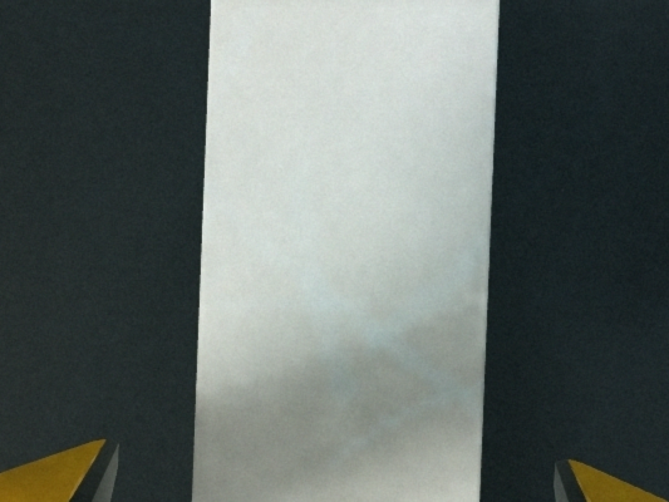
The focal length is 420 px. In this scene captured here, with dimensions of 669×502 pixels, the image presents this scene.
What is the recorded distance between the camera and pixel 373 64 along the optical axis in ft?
0.28

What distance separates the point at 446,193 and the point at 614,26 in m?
0.18

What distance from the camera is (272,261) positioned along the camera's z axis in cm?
8.7

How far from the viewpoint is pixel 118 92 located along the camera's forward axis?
201mm

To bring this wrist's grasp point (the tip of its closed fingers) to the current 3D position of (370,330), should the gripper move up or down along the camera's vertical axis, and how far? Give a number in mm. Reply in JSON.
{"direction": "up", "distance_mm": 42}

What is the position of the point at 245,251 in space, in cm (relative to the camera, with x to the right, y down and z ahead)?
(-1.8, 0.0, 8.7)

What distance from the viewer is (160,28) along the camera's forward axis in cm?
20.1

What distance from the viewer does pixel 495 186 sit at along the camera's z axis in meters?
0.20

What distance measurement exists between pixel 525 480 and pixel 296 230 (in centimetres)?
18.7

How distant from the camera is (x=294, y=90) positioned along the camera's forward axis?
87mm

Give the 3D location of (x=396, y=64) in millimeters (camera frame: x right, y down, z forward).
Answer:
(13, -39, 87)

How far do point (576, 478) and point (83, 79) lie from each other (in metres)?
0.24

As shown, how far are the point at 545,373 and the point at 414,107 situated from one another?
0.540ft

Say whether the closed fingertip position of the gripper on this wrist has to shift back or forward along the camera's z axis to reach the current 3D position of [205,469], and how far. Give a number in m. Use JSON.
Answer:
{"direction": "back", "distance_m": 0.032}

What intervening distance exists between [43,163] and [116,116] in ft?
0.14

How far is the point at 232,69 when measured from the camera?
8.7 cm

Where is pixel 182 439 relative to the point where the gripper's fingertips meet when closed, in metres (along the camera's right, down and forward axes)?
(-0.073, 0.032, 0.081)

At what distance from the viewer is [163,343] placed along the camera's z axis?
0.659 feet

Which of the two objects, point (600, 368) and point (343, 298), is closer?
point (343, 298)

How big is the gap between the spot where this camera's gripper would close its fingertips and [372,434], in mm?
39

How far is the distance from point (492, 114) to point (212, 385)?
3.19 inches

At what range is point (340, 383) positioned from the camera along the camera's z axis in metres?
0.09

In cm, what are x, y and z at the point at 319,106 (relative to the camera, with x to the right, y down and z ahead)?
(-0.3, -3.0, 8.7)

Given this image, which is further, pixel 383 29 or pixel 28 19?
pixel 28 19

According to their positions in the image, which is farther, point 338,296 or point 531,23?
point 531,23
